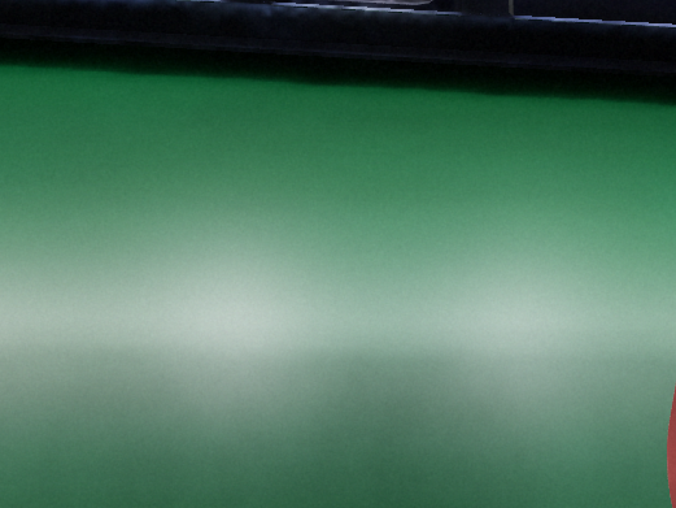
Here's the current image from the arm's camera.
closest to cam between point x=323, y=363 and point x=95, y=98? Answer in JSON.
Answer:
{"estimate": "point x=323, y=363"}
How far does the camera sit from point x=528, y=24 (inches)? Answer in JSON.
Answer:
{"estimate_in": 10.4}
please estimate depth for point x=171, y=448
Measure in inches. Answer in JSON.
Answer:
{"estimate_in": 8.8}
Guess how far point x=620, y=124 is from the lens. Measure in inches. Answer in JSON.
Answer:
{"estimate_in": 10.7}
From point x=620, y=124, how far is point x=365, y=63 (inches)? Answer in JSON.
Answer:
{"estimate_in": 3.2}
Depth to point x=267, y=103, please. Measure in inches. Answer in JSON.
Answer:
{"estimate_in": 10.8}
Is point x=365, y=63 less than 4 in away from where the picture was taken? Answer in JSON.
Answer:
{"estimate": false}
